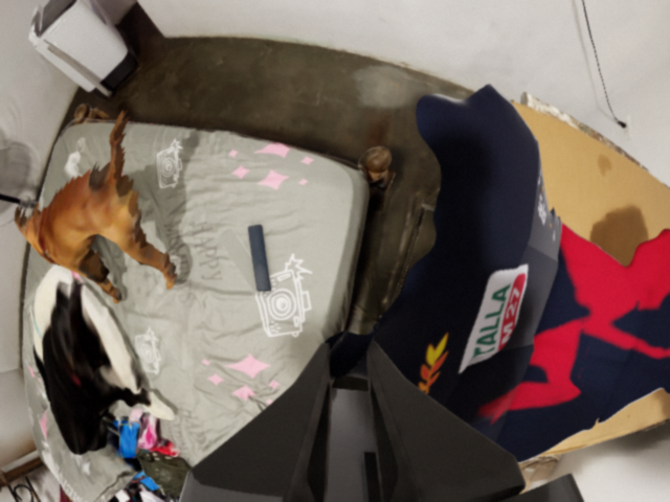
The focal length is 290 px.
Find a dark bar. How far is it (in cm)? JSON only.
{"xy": [255, 244], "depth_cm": 68.6}
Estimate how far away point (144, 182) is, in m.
0.738
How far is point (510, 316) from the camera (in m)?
0.180
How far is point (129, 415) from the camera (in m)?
0.702
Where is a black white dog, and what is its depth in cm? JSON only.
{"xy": [76, 386], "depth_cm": 57.6}
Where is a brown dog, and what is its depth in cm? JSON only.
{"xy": [52, 237], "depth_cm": 47.1}
